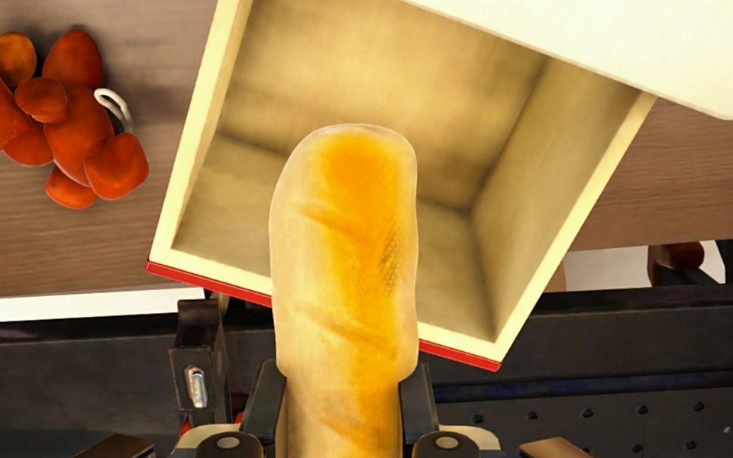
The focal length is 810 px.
> The orange plush toy near (43, 112) and the spot at pixel (214, 23): distance (centimetres)?
10.2 cm.
> depth from camera for the orange plush toy near (43, 112)
Measure in centimetres.
27.5 cm.
> Relative to the spot at pixel (286, 220), how far back does the spot at pixel (43, 201) sit (centimetres)?
16.4 cm.
> Is it more than 20 cm from the camera to the spot at pixel (134, 67)? (yes/no)
Yes.
